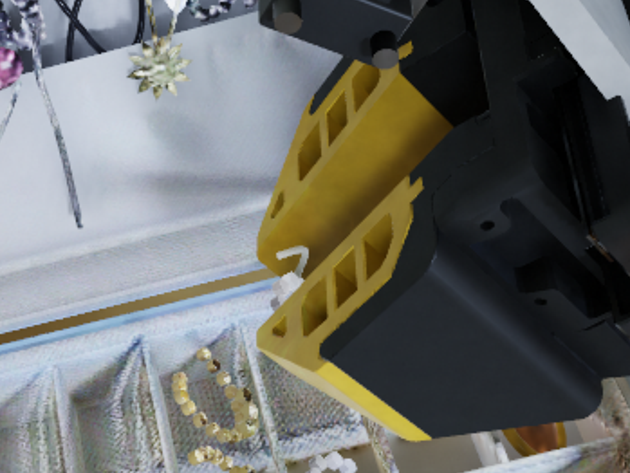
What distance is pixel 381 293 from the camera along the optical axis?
239 millimetres

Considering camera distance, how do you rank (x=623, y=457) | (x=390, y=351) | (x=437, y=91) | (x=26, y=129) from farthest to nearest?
(x=26, y=129) → (x=623, y=457) → (x=437, y=91) → (x=390, y=351)

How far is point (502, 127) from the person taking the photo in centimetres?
22.8

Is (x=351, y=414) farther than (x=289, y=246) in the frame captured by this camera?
Yes

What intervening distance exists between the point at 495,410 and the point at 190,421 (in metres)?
0.099

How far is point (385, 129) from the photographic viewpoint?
0.275 meters

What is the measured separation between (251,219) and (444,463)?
0.084 meters

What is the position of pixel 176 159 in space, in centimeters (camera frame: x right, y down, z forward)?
(-3.6, -2.0, 32.9)

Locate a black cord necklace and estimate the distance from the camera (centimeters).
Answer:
(73, 24), 30.9 centimeters

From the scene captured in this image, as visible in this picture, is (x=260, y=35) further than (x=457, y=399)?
Yes

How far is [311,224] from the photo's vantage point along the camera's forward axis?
294mm

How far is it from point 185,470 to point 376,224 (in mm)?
104

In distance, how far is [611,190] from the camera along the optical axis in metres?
0.207

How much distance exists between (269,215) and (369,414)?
0.057 metres

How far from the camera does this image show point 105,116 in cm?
31.8

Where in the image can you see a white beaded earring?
(320, 464)

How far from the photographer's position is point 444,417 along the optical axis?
26.4cm

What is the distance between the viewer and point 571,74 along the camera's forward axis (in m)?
0.232

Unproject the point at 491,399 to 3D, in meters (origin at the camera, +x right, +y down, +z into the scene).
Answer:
(0.035, 0.033, 0.259)
